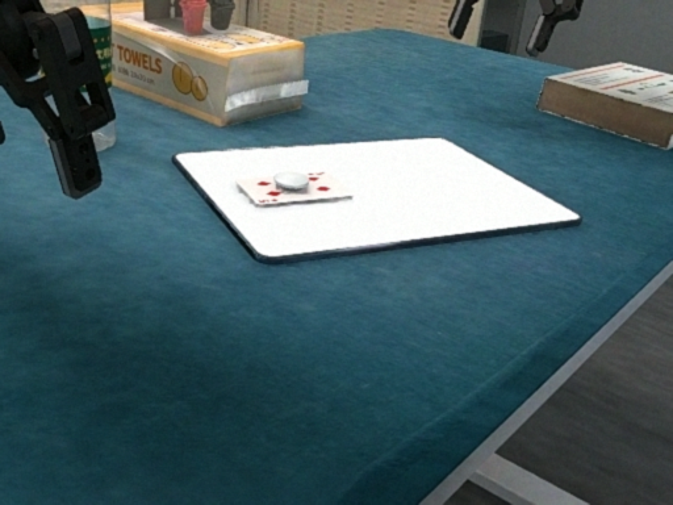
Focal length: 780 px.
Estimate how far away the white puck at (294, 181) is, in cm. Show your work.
True size ≈ 2.7 cm
Opposite edges: (275, 181), (308, 181)
Size in pixels = 308 − 275 = 33 px
Distance = focal length × true size ÷ size in pixels = 780 × 2.7 ÷ 33 = 63.8 cm
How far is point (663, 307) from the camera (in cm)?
211.1
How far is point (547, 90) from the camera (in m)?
0.978
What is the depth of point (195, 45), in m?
0.793
